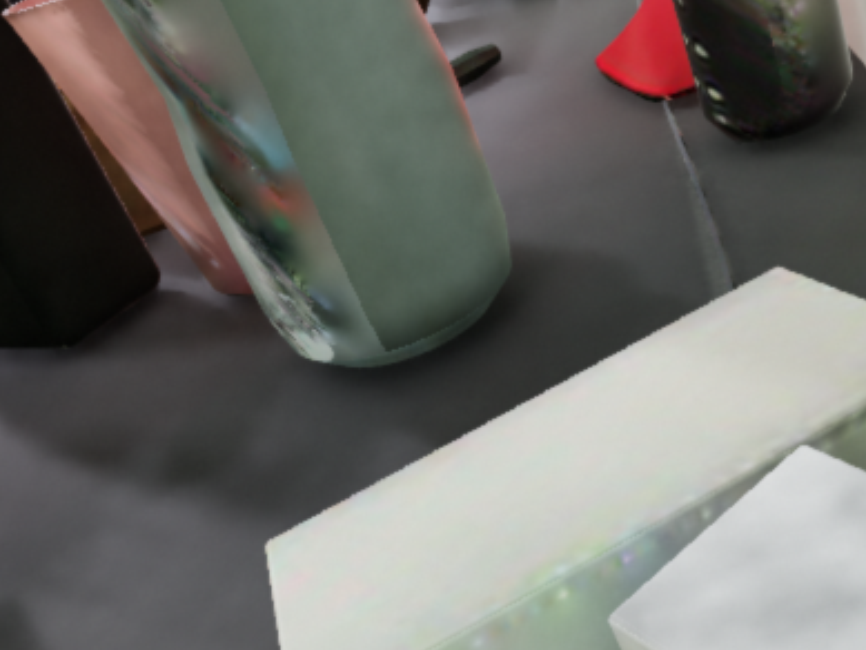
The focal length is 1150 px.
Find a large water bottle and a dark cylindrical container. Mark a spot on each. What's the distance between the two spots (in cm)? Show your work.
Large water bottle: pixel (377, 201), depth: about 33.8 cm
Dark cylindrical container: pixel (764, 52), depth: about 41.9 cm
Offset across the image: about 14.7 cm
Depth offset = 41.9 - 33.8 = 8.1 cm
Total distance = sqrt(offset across the image^2 + depth offset^2) = sqrt(14.7^2 + 8.1^2) = 16.8 cm
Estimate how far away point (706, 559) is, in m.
0.14
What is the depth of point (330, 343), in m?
0.37
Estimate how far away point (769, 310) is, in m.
0.20
